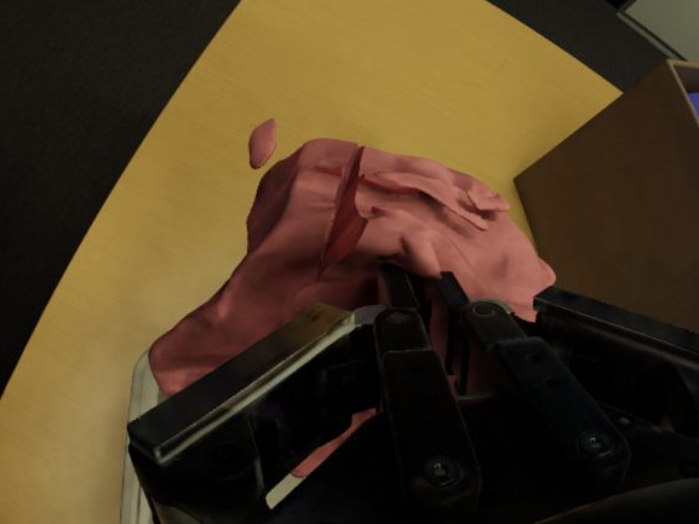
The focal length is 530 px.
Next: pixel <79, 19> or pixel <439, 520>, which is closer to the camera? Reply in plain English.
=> Of pixel <79, 19> and pixel <439, 520>, nearest the camera position is pixel <439, 520>.
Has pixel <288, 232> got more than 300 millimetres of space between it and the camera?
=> no
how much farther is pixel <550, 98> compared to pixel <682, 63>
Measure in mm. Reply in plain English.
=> From the viewpoint, pixel <550, 98> is farther than pixel <682, 63> by approximately 303 millimetres.
